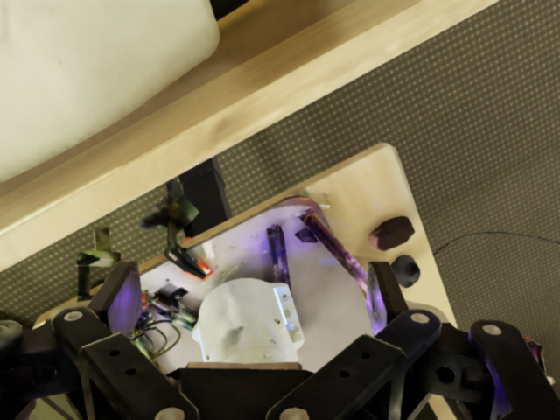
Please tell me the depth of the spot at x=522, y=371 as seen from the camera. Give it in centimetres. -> Around 11.7 centimetres
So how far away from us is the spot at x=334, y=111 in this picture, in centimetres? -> Around 158.7 centimetres
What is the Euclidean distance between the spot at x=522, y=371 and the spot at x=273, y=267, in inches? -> Around 28.3 inches
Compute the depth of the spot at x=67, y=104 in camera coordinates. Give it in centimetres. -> Around 22.8 centimetres
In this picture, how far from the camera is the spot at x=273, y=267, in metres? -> Around 0.829 metres
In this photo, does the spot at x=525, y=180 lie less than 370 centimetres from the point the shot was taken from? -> Yes
